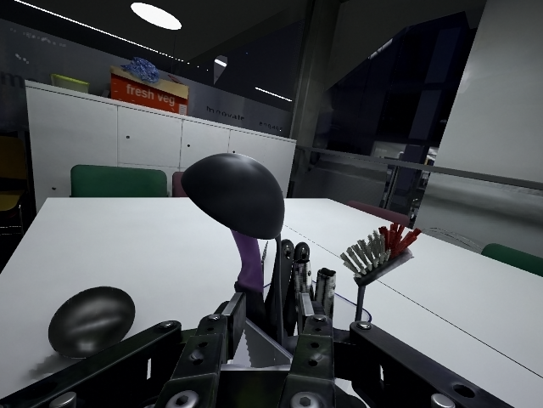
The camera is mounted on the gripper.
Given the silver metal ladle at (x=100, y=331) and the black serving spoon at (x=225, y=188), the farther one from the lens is the silver metal ladle.
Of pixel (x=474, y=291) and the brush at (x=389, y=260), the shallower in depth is the brush at (x=389, y=260).
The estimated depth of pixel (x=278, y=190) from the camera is seventeen centimetres.
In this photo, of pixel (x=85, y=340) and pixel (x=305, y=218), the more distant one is pixel (x=305, y=218).
